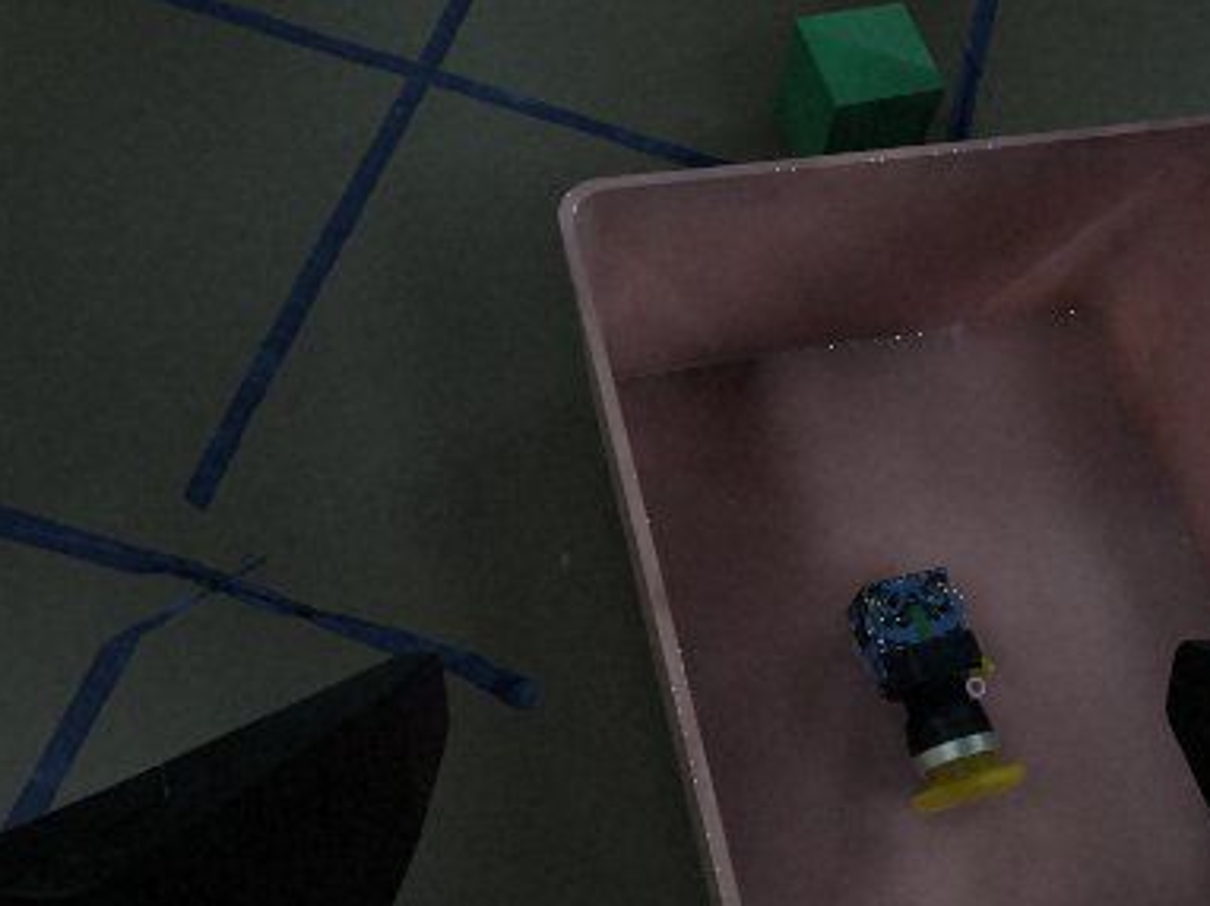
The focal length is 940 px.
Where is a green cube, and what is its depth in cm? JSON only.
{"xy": [847, 64], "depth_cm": 38.1}
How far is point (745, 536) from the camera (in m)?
0.351
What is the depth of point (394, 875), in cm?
9.5
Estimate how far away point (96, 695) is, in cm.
30.6
